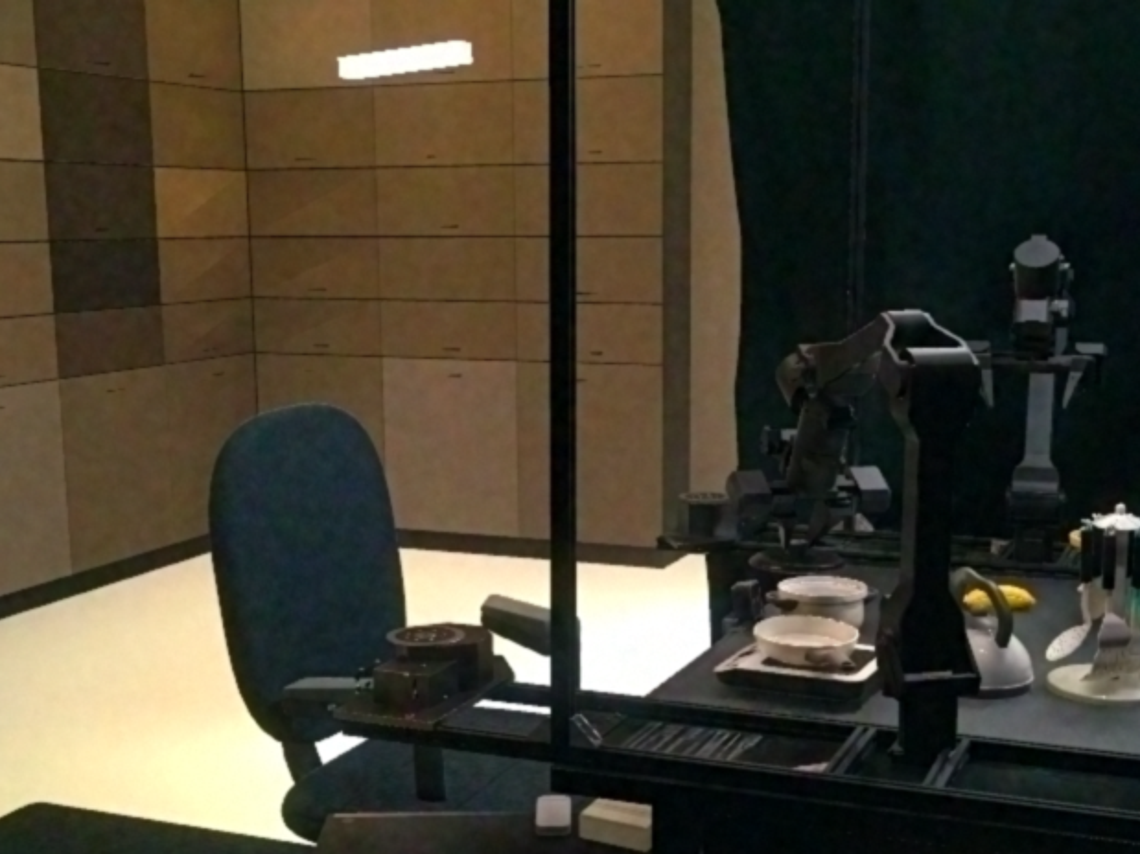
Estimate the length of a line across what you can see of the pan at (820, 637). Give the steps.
Physical size ≈ 11.6 cm
Edges: (753, 633), (854, 647)
Size in pixels = √((854 - 753)² + (647 - 633)²) = 102 px
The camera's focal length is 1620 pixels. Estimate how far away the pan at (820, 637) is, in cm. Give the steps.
Distance = focal length · physical size / size in pixels = 1620 · 11.6 / 102 = 184.2 cm
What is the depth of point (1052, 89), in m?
2.469
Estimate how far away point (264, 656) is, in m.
2.272
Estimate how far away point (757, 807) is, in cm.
151.2
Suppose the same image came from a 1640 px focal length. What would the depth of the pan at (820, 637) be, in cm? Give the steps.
Distance = focal length · physical size / size in pixels = 1640 · 11.6 / 102 = 186.5 cm
